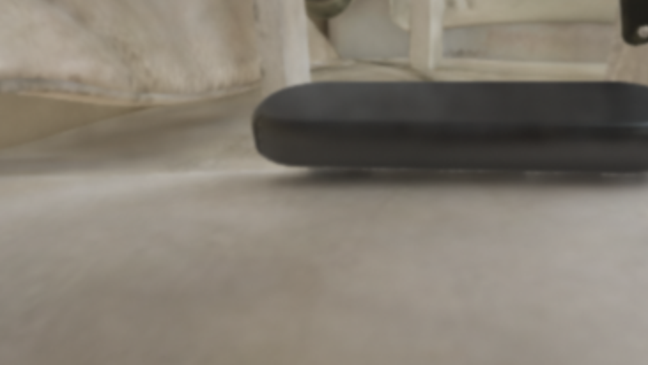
How far off is the dark grey oblong case at <291, 132> from whoever took this picture? [inches] Answer: 5.6
How far off is the surface at <236, 358> from whoever took this picture? [inches] Answer: 3.5
How far off is the surface at <167, 31> from whoever took this picture? [inches] Answer: 14.8
How far off is the surface at <280, 270> from whoever took this picture? [inches] Answer: 4.2
How far off is the surface at <507, 232> from whoever took this picture? [inches] Answer: 4.1
How far off is the surface at <340, 185> from whoever took this picture? [inches] Answer: 5.5
Compute the norm of the vector from the dark grey oblong case at <291, 132> to the surface at <236, 358>. [inches] Answer: 2.6
